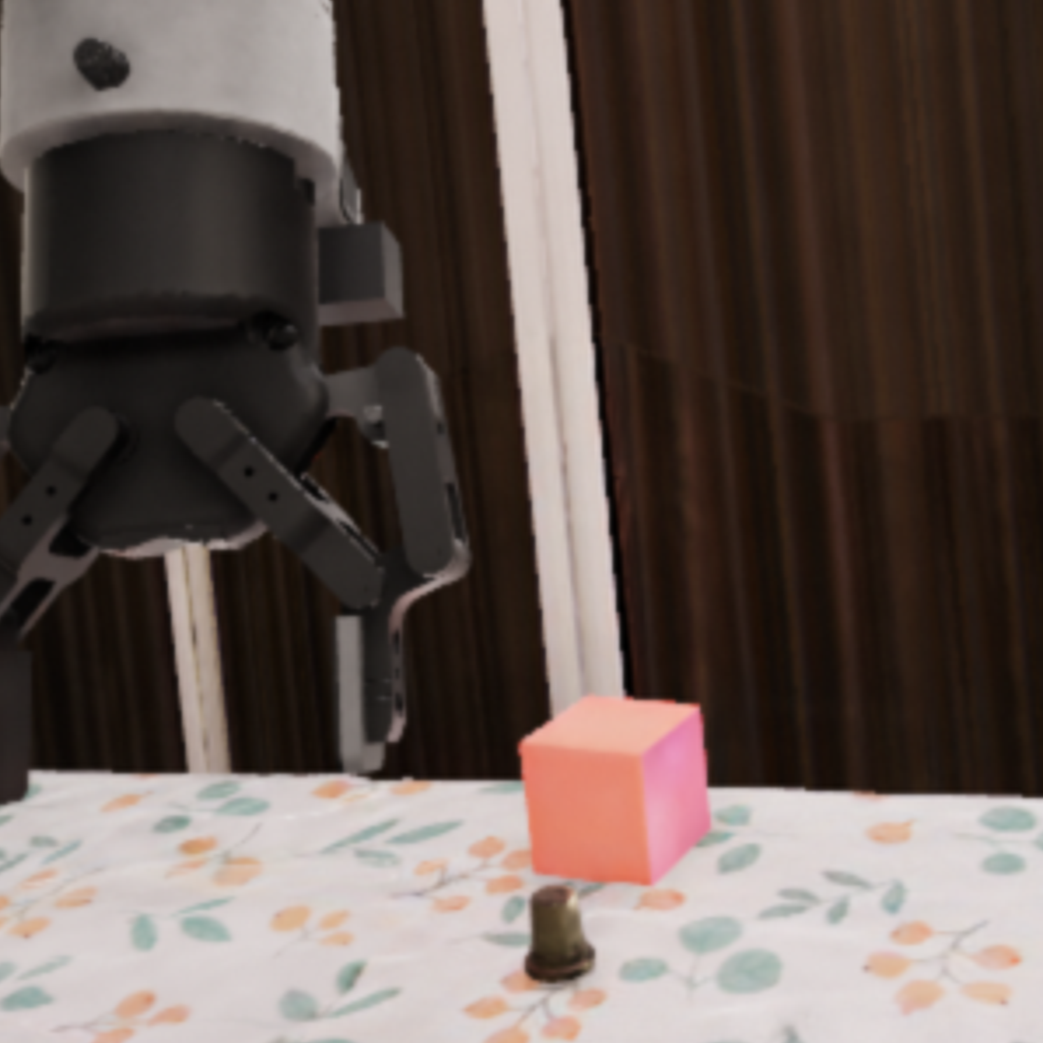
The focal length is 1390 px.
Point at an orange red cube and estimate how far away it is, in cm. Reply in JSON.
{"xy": [586, 820], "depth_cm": 70.0}
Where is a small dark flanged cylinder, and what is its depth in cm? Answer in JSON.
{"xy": [565, 957], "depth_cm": 61.1}
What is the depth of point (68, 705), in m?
1.219
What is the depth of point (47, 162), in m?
0.354
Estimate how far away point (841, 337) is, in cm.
108.0
